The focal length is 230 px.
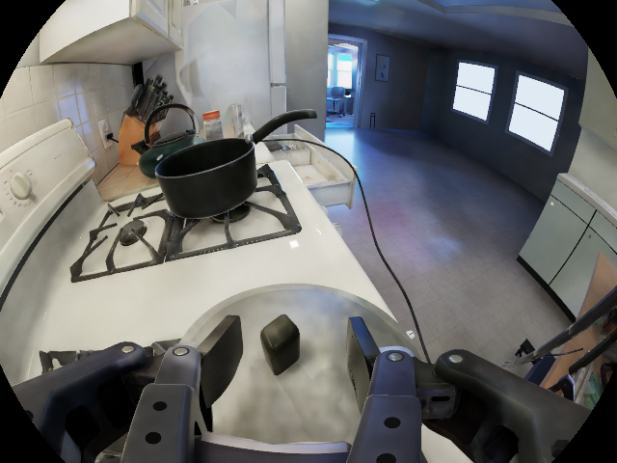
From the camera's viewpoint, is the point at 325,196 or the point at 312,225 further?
the point at 325,196

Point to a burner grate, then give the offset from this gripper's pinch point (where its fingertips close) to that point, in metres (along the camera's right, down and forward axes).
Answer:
[293, 229], offset (-0.016, -0.054, 0.258)

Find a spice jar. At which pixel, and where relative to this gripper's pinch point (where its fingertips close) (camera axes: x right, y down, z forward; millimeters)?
[209,122], offset (-239, -321, 392)

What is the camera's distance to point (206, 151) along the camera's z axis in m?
0.442

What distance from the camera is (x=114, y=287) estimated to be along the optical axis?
0.861ft

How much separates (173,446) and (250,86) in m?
1.349

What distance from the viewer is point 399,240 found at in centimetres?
178.1

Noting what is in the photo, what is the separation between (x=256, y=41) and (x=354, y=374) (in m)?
1.368

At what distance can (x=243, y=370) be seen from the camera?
0.348 feet

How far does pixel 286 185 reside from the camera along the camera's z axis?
1.609ft

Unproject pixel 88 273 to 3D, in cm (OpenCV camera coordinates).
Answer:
(-40.1, 7.6, 28.0)

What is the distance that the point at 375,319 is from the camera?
150 mm

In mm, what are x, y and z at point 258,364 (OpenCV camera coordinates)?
(-27, 72, 110)

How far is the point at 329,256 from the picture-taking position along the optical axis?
1.059 ft

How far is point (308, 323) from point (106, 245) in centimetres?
48.4

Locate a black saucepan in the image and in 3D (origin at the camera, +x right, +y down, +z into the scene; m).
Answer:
(190, 194), at (-0.178, -0.056, 0.315)

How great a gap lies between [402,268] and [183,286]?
152.4 cm

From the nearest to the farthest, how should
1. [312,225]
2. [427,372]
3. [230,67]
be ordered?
[427,372]
[312,225]
[230,67]

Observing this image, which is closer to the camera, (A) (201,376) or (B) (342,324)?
(A) (201,376)

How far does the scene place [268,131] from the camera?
0.410 metres
